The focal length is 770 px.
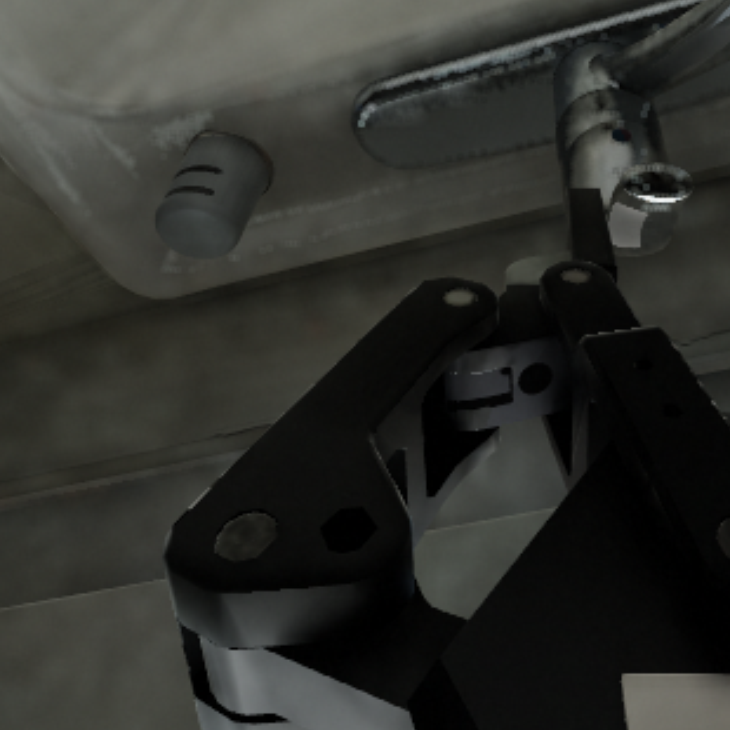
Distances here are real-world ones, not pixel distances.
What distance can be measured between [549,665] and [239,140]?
1.214 ft

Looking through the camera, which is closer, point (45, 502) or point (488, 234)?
point (488, 234)

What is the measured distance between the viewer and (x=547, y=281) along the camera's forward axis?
0.12 meters

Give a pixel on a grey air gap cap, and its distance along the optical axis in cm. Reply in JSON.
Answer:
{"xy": [191, 224], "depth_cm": 38.5}

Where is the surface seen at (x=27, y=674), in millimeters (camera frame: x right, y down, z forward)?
(-139, 124, 429)

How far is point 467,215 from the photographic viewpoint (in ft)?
1.37

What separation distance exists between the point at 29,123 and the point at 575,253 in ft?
1.19

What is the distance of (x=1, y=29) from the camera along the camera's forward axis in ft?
1.27

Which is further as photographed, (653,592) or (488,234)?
(488,234)

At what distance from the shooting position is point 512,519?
13.82 inches

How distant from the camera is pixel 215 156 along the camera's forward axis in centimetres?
39.4

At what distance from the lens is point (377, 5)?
0.38 meters

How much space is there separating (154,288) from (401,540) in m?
0.43

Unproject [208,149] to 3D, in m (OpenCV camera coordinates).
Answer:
(-0.076, -0.111, 0.398)

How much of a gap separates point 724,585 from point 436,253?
0.41 meters

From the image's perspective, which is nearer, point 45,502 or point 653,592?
point 653,592

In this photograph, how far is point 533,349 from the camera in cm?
11.7

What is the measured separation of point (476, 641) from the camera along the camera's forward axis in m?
0.08
